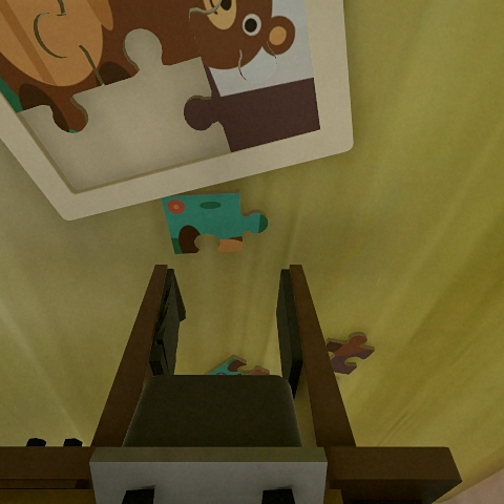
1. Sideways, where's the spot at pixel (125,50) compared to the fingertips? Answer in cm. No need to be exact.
Best guess: 3 centimetres to the left.
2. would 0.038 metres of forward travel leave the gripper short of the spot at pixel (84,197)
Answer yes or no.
no
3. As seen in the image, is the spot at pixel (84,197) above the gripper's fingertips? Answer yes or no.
Yes.
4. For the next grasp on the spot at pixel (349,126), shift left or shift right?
Confirmed: right.
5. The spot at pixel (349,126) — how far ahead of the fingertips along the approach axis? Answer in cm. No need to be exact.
2 centimetres ahead.
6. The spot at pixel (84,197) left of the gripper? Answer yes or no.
yes
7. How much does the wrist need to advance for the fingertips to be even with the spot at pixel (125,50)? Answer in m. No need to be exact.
Estimated 0.02 metres.
